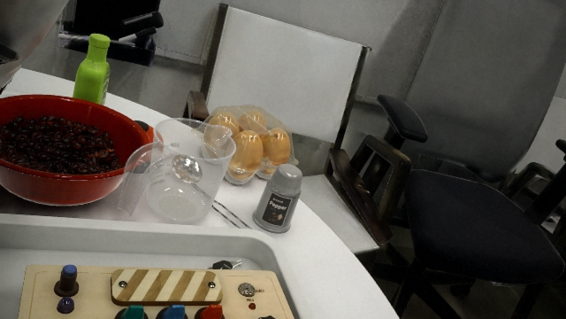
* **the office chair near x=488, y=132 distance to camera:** 153 cm
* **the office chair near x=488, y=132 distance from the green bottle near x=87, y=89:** 130 cm
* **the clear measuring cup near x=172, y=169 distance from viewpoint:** 46 cm
